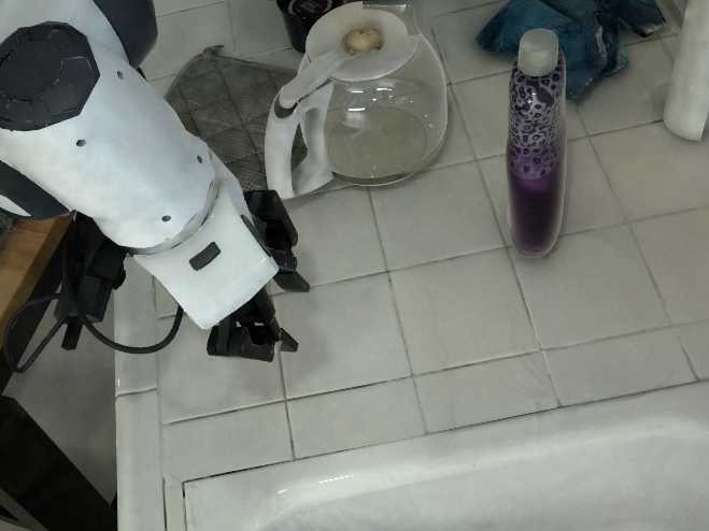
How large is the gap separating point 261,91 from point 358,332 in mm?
324

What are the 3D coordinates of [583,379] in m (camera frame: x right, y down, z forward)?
(0.189, 0.095, 0.785)

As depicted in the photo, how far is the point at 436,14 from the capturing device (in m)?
1.067

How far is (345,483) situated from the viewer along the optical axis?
757 millimetres

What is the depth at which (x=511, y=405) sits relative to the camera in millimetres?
779

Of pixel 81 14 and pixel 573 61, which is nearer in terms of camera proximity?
pixel 81 14

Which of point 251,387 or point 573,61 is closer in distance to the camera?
point 251,387

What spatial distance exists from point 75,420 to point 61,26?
1495 mm

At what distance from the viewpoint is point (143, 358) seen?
845 millimetres

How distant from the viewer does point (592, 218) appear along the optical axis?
87.8cm

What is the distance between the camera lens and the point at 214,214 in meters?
0.581

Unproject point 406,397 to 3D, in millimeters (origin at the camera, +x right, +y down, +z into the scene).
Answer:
(43, 112, 794)

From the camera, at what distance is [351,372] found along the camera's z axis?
0.813 metres

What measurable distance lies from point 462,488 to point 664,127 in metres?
0.413

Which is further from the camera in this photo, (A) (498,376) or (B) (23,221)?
(B) (23,221)

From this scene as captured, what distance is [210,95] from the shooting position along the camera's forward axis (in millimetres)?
1022

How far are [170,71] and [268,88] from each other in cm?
13.6
